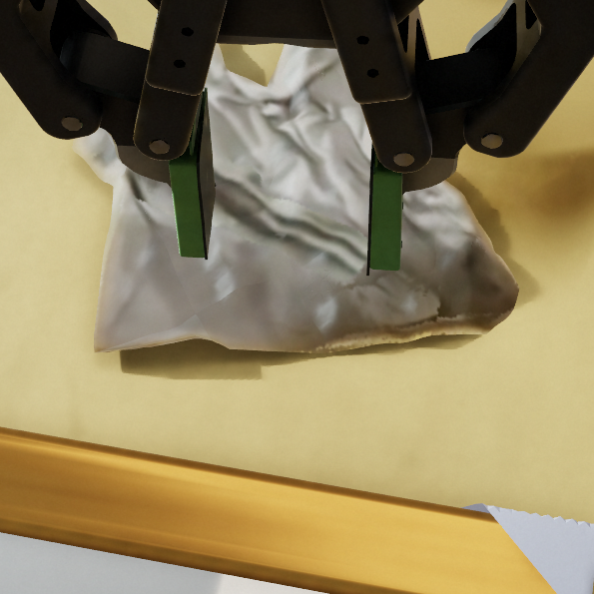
Tell me the distance from the camera to the spot at pixel column 268, row 221. Answer in a sentence.
Answer: The camera is 48.5 cm from the spot at pixel column 268, row 221.
As seen in the photo, which lies farther from the camera: the spot at pixel column 391, row 128 or the spot at pixel column 289, row 333? Answer in a sentence.
Answer: The spot at pixel column 289, row 333 is deeper.
How far off is the spot at pixel column 1, row 7 from the spot at pixel column 289, row 333? Tell me briefly.
Answer: approx 20.3 cm
